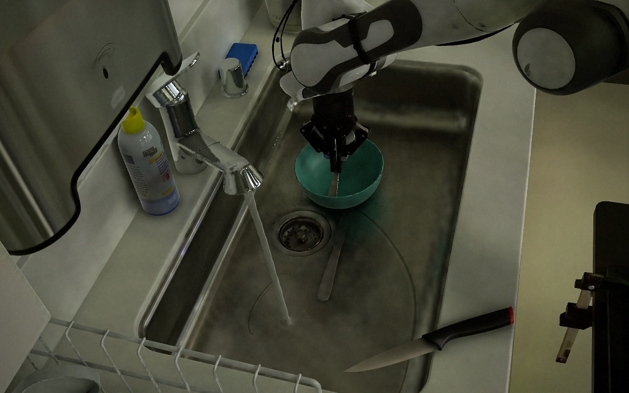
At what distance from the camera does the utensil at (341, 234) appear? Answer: 122.8 centimeters.
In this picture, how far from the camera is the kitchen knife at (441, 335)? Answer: 88.9 centimeters.
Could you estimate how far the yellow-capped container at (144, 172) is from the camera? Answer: 102.7 centimeters.
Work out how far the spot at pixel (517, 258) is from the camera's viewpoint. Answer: 98.4 centimeters.
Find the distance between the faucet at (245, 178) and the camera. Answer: 91.0 centimeters.
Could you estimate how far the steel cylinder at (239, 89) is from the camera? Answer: 129.6 centimeters.
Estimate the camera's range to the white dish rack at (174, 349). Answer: 71.2 centimeters.
